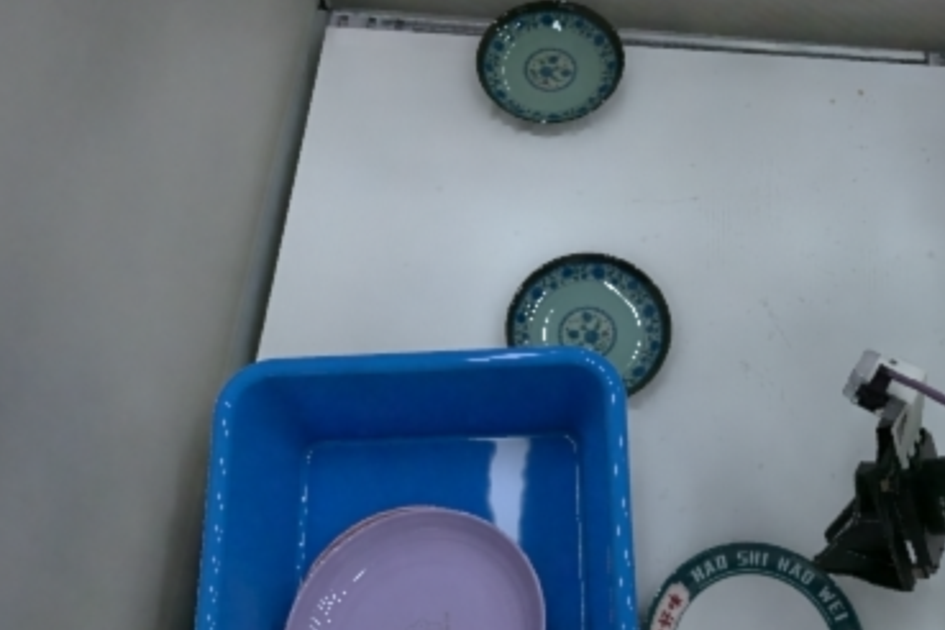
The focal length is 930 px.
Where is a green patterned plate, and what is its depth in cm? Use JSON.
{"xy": [559, 57], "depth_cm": 95.4}
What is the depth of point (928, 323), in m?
0.856
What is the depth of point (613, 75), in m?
0.938
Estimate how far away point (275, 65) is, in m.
0.904
